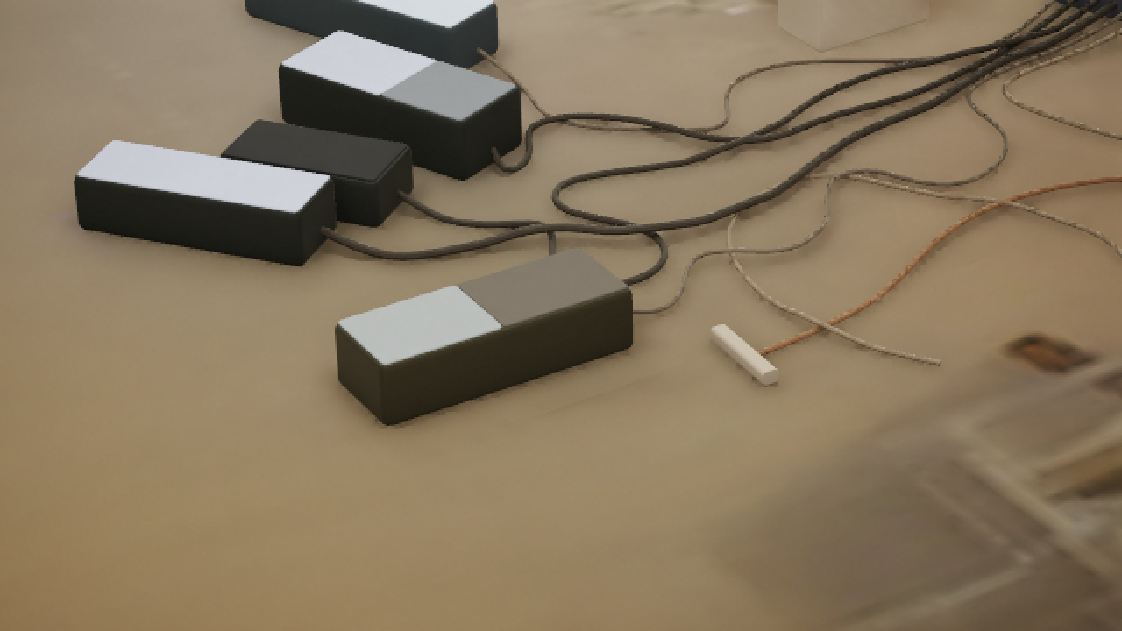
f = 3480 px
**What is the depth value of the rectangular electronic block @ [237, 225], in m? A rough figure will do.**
1.6 m or so.

